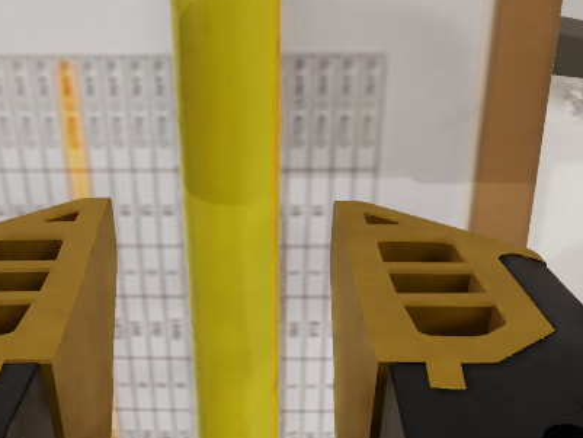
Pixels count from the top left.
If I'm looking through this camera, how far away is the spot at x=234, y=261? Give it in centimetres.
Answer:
Around 18.5 cm
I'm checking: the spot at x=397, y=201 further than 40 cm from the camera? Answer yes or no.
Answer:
No
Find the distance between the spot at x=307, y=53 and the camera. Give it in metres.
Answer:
Around 0.165 m
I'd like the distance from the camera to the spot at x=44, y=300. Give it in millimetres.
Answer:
Around 120 mm
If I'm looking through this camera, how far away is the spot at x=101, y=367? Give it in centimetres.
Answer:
Around 14.6 cm
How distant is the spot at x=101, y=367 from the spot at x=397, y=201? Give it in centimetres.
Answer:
Around 6.4 cm
